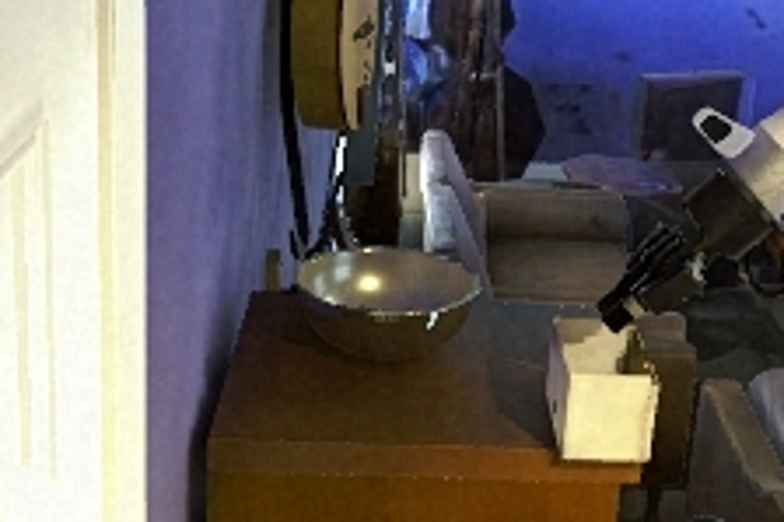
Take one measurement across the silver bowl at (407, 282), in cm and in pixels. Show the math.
Physical size ≈ 17.3 cm
Opposite edges: (301, 303), (471, 303)
Apparent size = 471 - 301 = 170 px
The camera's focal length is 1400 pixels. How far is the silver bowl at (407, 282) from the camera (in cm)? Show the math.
Depth = focal length × physical size / apparent size = 1400 × 17.3 / 170 = 142.5 cm
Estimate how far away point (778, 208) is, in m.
1.260
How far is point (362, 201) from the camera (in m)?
2.586
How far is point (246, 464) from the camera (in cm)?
128.1
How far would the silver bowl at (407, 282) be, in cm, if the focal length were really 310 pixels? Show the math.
Depth = focal length × physical size / apparent size = 310 × 17.3 / 170 = 31.5 cm
